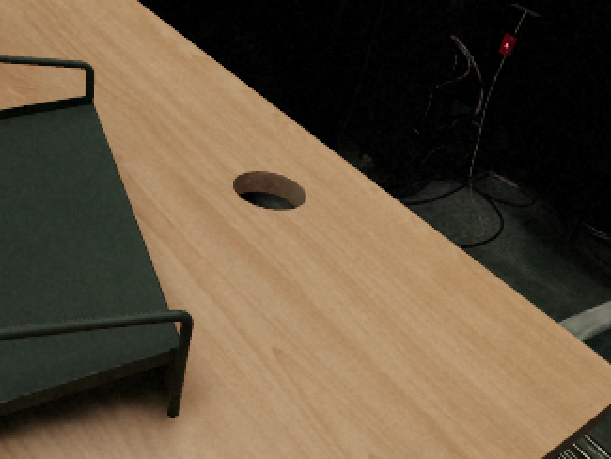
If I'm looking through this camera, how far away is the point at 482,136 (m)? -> 1.981m
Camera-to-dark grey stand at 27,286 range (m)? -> 0.313m
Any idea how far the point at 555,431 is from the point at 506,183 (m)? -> 1.813m
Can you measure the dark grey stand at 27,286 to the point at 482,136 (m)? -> 1.812m
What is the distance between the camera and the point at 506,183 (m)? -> 2.056m
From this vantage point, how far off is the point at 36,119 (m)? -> 0.428m
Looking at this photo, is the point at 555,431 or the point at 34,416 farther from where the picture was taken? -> the point at 555,431
